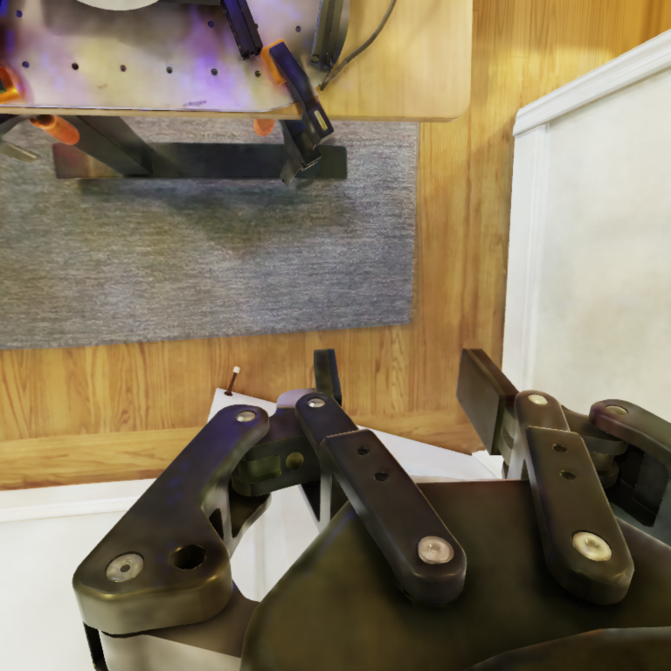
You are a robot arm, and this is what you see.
> What forward advance puts the fingertips level with point (119, 38)? Answer in mm. Digits only.
330
> Compute the lateral displacement of point (455, 58) from the center of the fingertips. Answer in mm. Digits only. Use signs: + is left.
-119
> Tell me the gap between the fingertips and point (357, 107). Answer in mm. Digits only.
376
